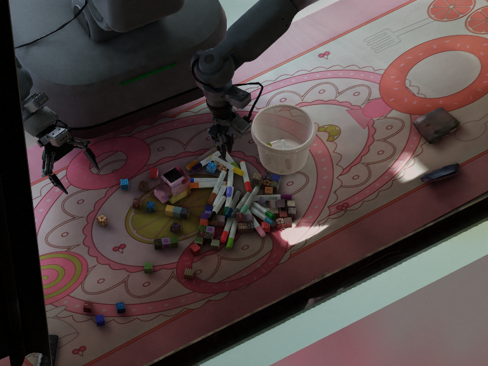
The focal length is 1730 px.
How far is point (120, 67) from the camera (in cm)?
444.8
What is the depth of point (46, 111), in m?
4.184
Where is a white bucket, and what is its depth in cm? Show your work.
Position in the image: (285, 160)
Opposite edges: (274, 104), (297, 171)
Apparent size = √((297 - 274)² + (171 - 104)²) = 71 px
Physical size ≈ 18.5 cm
Distance = focal length × physical size / apparent size = 1730 × 18.5 / 71 = 450.8 cm
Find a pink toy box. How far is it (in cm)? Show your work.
Position in the image: (178, 190)
Opposite edges: (155, 196), (188, 176)
Apparent size = √((188 - 155)² + (196 - 176)²) = 39 px
Physical size ≈ 10.3 cm
Distance = focal length × physical size / apparent size = 1730 × 10.3 / 39 = 456.9 cm
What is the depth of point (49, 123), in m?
4.183
